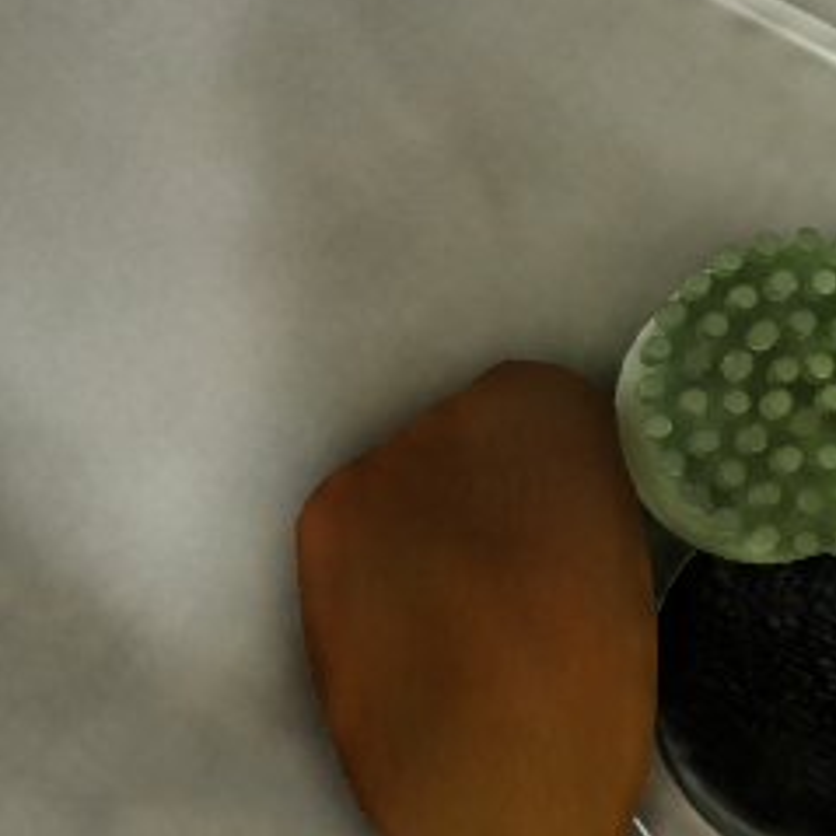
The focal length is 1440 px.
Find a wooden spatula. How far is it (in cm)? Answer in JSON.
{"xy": [533, 596], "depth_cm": 30.5}
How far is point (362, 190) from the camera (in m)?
0.320
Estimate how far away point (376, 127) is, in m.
0.320
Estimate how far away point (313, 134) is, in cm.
32.0
